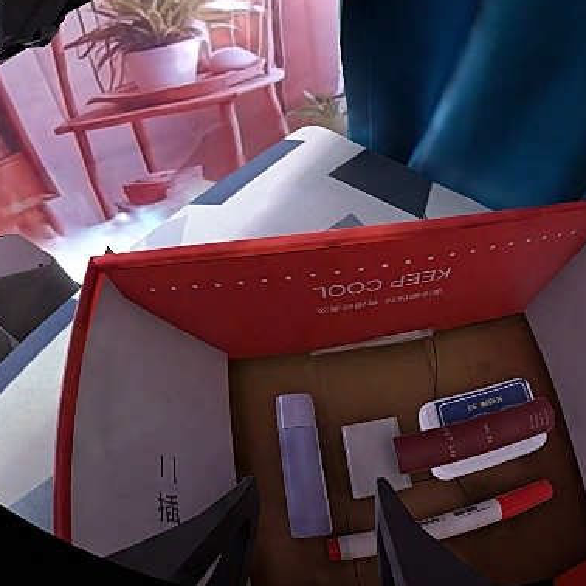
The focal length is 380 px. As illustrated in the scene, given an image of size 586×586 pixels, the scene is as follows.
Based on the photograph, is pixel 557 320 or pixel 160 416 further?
pixel 557 320

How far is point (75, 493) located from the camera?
120 millimetres

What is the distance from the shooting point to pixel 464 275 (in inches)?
7.53

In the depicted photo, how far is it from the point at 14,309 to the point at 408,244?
635mm

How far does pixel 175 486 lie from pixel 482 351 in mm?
215

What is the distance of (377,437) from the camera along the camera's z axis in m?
0.21

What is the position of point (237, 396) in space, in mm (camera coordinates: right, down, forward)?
(-39, 71, 253)

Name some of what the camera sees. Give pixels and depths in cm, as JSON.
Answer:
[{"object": "red white marker", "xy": [472, 515], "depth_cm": 17.9}, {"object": "lavender tube", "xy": [296, 448], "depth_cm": 19.7}, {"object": "dark red cylinder tube", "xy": [453, 437], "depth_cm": 18.0}]

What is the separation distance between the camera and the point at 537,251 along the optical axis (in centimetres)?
18.3

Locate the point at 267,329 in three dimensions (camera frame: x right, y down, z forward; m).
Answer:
(-0.015, 0.021, 0.220)

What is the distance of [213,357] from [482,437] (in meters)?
0.16

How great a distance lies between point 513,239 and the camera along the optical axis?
0.17 meters

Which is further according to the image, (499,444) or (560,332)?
(560,332)

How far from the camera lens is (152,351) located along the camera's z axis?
0.19m

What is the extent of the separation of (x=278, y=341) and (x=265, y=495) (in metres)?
0.10

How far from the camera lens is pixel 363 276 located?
0.594 feet

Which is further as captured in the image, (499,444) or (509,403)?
(509,403)

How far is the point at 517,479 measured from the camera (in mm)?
196
